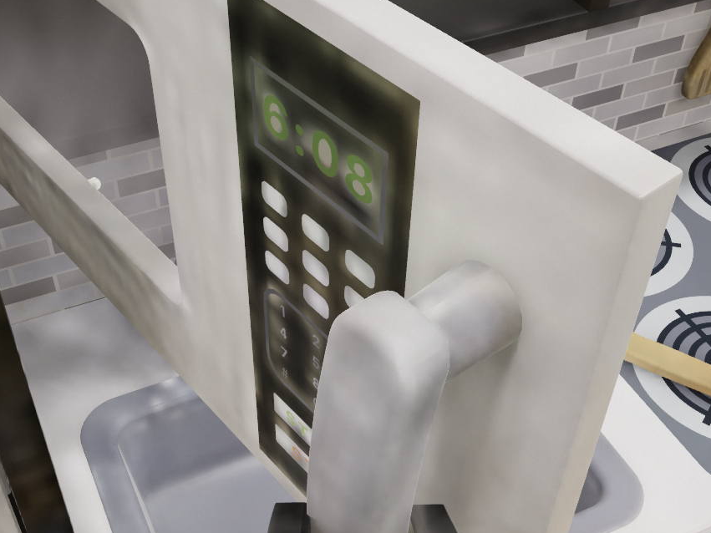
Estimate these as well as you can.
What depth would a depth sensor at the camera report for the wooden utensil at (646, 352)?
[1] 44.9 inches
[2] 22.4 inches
2

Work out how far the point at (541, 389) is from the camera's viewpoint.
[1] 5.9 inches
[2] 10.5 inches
1

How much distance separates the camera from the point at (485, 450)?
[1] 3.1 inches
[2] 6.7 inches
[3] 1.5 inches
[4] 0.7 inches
2

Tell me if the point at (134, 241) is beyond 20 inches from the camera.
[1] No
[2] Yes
1

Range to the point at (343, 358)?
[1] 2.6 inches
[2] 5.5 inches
2

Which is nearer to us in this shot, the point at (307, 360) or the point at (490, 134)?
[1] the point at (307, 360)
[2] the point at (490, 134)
2

